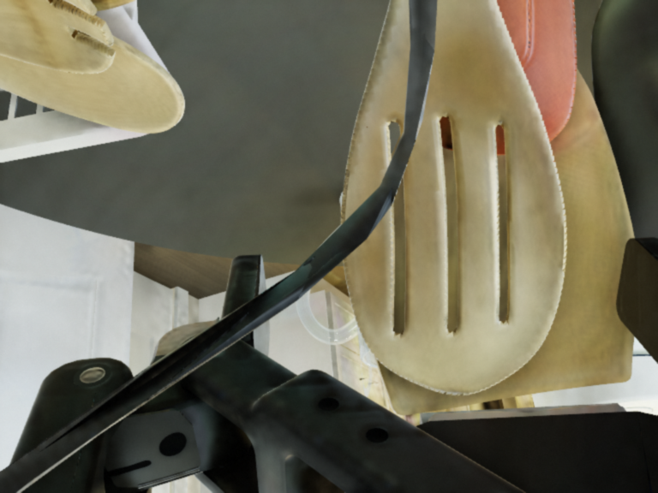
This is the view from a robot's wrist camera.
The surface at x=337, y=82 and the slotted wooden utensil @ x=463, y=82 are 0.294 m apart.
Between the slotted wooden utensil @ x=463, y=82 and the surface at x=278, y=56, the one more in the foreground is the slotted wooden utensil @ x=463, y=82.
The surface at x=337, y=82 lies at roughly 0.454 m from the camera.
The picture puts the surface at x=523, y=146 at a depth of 0.172 m.
The estimated depth of the surface at x=256, y=72 from the camera is 0.438 m.
Of the two, the surface at x=434, y=465 and the surface at x=630, y=407, the farther is the surface at x=630, y=407.
A straight line from the surface at x=434, y=465 to the surface at x=256, y=72 would be 0.390 m long.
The depth of the surface at x=223, y=429 is 0.114 m.
